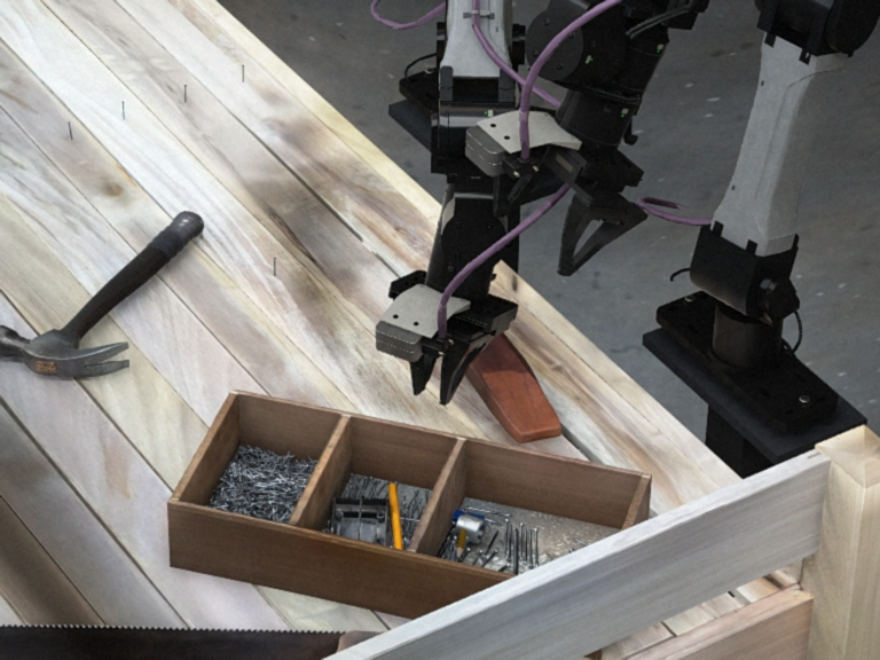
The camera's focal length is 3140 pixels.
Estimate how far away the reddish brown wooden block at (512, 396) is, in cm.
292.0
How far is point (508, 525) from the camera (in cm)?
274.1
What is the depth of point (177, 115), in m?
3.254
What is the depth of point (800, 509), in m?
2.604
